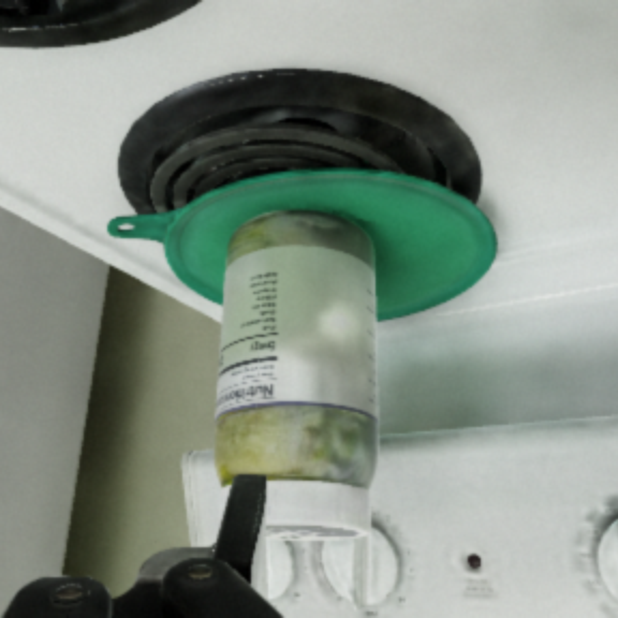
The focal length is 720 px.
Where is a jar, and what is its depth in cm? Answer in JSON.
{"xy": [312, 344], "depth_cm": 34.1}
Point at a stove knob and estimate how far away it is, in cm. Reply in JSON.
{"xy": [374, 578], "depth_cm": 42.1}
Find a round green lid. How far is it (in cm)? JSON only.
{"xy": [417, 239], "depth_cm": 40.6}
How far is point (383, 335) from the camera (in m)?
0.52
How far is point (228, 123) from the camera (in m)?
0.39
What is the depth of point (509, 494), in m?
0.39
